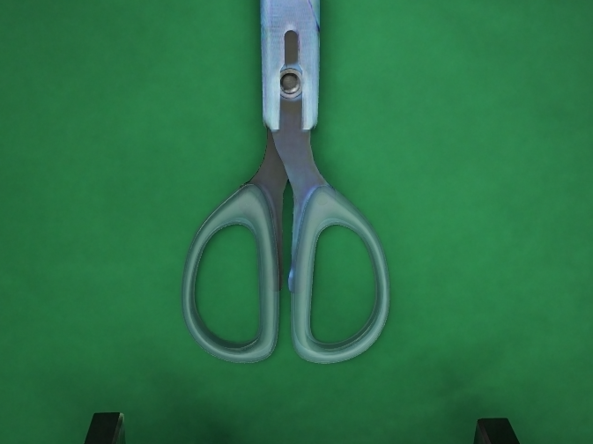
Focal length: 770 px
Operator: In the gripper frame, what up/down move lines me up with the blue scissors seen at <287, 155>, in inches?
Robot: up 2.1 inches
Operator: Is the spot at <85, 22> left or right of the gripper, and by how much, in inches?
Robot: left 2.4 inches
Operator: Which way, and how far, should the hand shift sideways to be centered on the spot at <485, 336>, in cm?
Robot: right 6.3 centimeters
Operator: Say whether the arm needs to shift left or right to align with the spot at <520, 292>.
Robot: right
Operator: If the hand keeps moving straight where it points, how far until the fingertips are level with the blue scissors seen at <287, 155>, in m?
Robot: approx. 0.062 meters
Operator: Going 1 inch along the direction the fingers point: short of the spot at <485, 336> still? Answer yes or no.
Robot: yes
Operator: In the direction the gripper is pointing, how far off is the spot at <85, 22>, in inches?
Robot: approx. 2.8 inches
